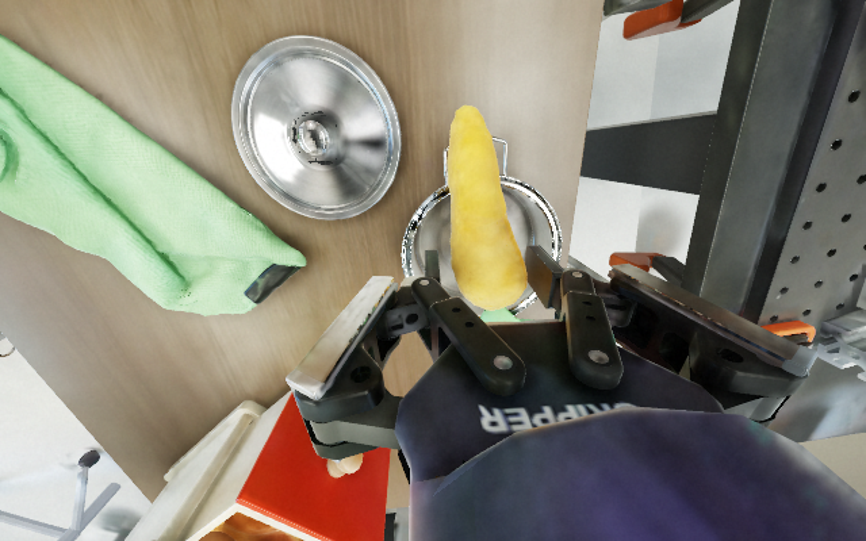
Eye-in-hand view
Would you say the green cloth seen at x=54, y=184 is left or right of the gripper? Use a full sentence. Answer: Relative to my fingers, the green cloth seen at x=54, y=184 is on my left.
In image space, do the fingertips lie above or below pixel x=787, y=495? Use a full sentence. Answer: The fingertips appear above pixel x=787, y=495 in the photo.
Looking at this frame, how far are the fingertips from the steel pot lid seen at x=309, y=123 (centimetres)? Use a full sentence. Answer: The steel pot lid seen at x=309, y=123 is located 12.5cm from the end effector's fingertips.
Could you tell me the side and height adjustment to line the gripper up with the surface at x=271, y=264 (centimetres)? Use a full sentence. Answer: Along its own axes, the gripper should go toward the surface at x=271, y=264 by 14.3cm to the left and 1.3cm down.
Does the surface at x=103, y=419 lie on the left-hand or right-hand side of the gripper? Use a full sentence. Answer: The surface at x=103, y=419 lies to the gripper's left.
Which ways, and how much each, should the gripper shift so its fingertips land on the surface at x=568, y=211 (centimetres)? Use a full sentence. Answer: Expressed in the hand's own frame, the displacement to the surface at x=568, y=211 is 6.7cm to the right, 2.0cm up and 3.4cm forward.
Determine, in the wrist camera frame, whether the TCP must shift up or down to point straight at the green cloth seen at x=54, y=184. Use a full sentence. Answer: Judging by the wrist camera, the tool tip reaches alignment with the green cloth seen at x=54, y=184 by moving up.
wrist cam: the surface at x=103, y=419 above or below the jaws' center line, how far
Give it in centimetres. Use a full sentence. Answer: According to the wrist camera, the surface at x=103, y=419 sits relative to the claw's center line at 17.5cm down.
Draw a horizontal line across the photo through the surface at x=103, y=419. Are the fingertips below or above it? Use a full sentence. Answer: In the photo, the fingertips are above the surface at x=103, y=419.
